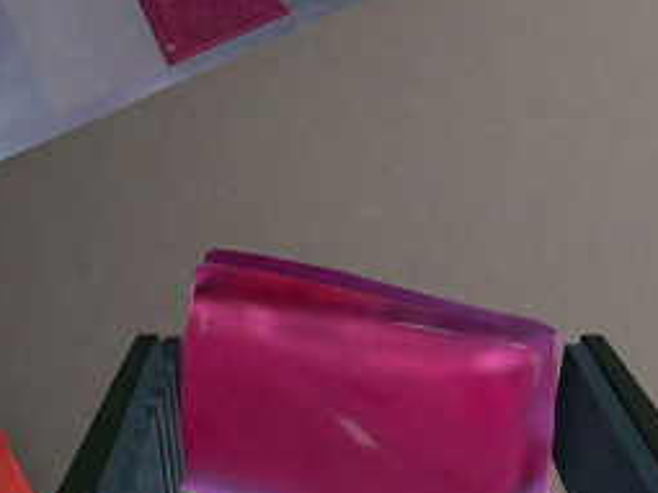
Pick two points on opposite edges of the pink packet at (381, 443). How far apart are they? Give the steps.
Physical span ≈ 6.4 cm
Endpoints: (180, 394), (549, 484)
Span in pixels = √((549 - 180)² + (484 - 394)²) = 380 px
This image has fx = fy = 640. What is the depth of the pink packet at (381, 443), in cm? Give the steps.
Distance from the camera = focal length × physical span / span in pixels = 640 × 6.4 / 380 = 10.8 cm
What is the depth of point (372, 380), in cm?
9.8
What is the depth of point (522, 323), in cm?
11.2
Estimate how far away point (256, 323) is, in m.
0.096
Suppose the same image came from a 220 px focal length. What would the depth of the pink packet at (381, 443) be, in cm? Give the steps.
Distance from the camera = focal length × physical span / span in pixels = 220 × 6.4 / 380 = 3.7 cm
